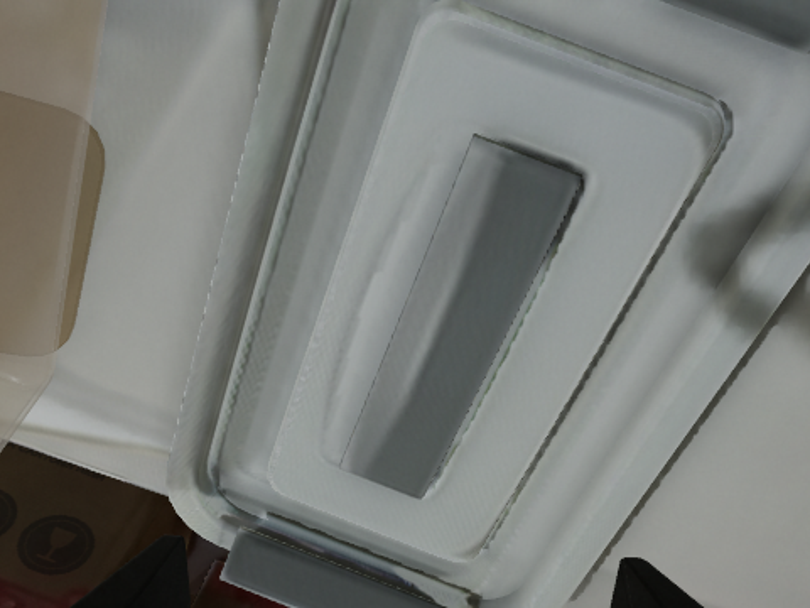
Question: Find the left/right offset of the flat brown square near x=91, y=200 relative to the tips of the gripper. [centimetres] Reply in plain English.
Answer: Measured left/right from the fingertips, the flat brown square near x=91, y=200 sits 9.9 centimetres to the left.

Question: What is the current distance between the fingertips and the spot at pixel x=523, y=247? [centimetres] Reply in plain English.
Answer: Distance from the claw tips to the spot at pixel x=523, y=247 is estimated at 12.1 centimetres.

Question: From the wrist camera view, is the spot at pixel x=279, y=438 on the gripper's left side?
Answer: yes

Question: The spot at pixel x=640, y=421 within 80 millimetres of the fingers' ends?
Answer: no

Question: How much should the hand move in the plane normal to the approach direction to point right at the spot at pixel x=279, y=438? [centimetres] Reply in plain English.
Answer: The in-plane displacement from the gripper axis to the spot at pixel x=279, y=438 amounts to 4.1 centimetres to the left and 7.6 centimetres down.

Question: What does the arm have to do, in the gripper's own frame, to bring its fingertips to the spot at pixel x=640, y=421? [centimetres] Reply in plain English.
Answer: In the end effector's frame, the offset from the fingertips to the spot at pixel x=640, y=421 is 7.5 centimetres to the right, 5.3 centimetres down and 12.2 centimetres forward.

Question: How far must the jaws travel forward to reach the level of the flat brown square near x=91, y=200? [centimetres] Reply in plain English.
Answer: Along where the gripper points, the separation between its tips and the flat brown square near x=91, y=200 is 15.3 centimetres.

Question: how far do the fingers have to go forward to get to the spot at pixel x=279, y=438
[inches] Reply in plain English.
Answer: The gripper's remaining advance to be level with the spot at pixel x=279, y=438 is 5.6 inches.

